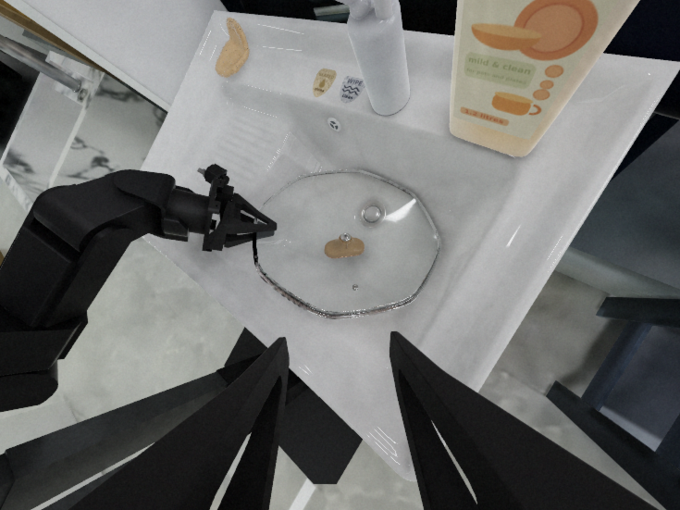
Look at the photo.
distance from camera to the white gooseneck tap seen at (377, 42): 23.6 cm
distance from camera to pixel (399, 179): 44.3 cm
distance from camera to pixel (184, 343): 145.0 cm
